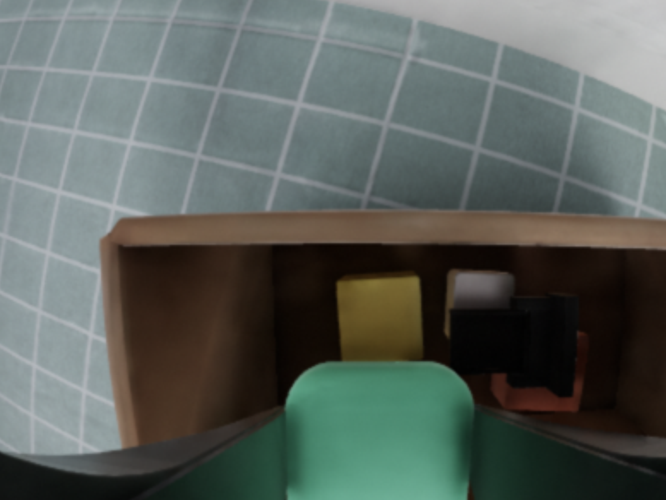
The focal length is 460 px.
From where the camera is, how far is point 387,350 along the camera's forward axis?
0.186 m

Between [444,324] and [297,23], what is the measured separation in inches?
6.96

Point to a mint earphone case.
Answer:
(380, 451)

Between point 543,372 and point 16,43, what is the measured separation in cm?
39.0

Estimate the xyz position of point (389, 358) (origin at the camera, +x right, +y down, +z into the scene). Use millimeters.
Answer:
(23, 45, 185)

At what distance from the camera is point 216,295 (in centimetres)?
15.7

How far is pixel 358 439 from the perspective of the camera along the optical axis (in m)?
0.092

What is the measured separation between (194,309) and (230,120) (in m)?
0.130

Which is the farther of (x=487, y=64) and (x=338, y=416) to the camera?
(x=487, y=64)

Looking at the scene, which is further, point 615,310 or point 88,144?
point 88,144

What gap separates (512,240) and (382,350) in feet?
0.354

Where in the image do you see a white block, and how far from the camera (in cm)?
[466,288], 18.2 cm

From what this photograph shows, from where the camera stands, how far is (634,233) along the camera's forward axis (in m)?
0.083

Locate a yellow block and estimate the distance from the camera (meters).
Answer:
[380, 322], 0.186 meters

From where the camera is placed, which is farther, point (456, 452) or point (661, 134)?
point (661, 134)

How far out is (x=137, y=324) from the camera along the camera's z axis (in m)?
0.107

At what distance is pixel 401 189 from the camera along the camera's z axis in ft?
0.727

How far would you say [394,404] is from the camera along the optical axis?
9.2 cm

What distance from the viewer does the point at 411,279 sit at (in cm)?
18.4

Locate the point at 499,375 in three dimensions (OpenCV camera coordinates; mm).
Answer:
(76, 57, 195)
